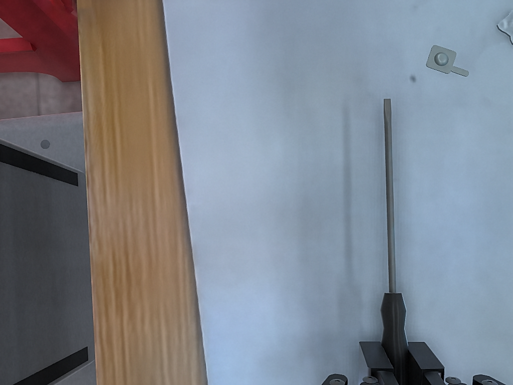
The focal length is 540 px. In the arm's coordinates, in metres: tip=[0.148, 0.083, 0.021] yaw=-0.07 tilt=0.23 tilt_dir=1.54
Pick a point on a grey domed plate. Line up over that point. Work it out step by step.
Grey domed plate: at (440, 56)
Going straight down, the gripper lands at: (382, 356)
Offset right in the image: about 0.026 m
Offset up in the image: about 0.116 m
Image right, in the arm's axes = (cos(yaw), sin(yaw)) = (cos(-0.07), sin(-0.07)) = (0.998, -0.070)
Image up, in the arm's axes = (-sin(yaw), cos(yaw)) = (0.070, 0.998)
Move = offset right * image right + offset up * image up = 0.026 * (0.998, -0.070) + 0.116 * (0.070, 0.998) = (0.034, 0.114) m
Target = tip + move = (0.148, 0.083) + (0.034, 0.114) = (0.182, 0.197) m
Distance to move = sqrt(0.034^2 + 0.114^2) = 0.119 m
Lined up to begin with (within 0.02 m)? 0.119 >= 0.02, so no
